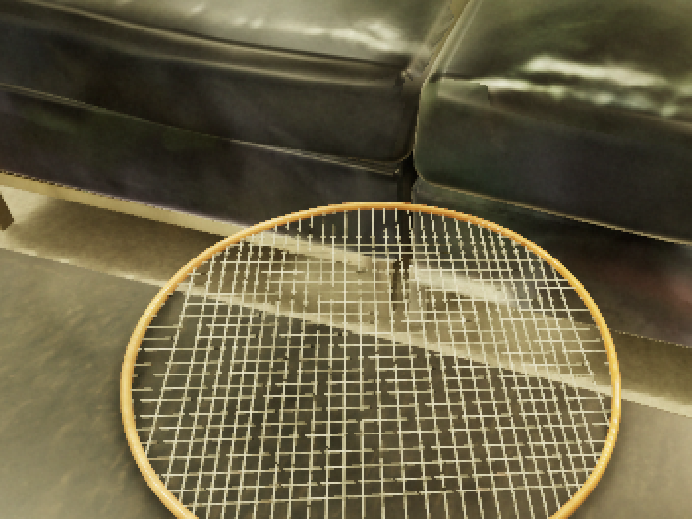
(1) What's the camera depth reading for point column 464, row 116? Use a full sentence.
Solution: Point column 464, row 116 appears at a camera distance of 71.7 centimeters.
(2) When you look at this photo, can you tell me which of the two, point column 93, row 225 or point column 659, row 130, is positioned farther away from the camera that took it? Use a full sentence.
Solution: Comparing how far point column 93, row 225 and point column 659, row 130 are from the camera, the farther is point column 93, row 225.
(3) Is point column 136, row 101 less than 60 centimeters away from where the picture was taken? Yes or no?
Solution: No
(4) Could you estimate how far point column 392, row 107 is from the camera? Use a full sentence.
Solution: Seen from the camera, point column 392, row 107 lies at a depth of 75.1 centimeters.
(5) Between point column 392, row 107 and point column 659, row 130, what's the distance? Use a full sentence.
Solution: A string stretched from point column 392, row 107 to point column 659, row 130 would measure 27.2 centimeters.
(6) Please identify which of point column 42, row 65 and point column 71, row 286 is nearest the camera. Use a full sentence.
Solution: When point column 42, row 65 and point column 71, row 286 are compared by distance to the camera, the closer is point column 71, row 286.
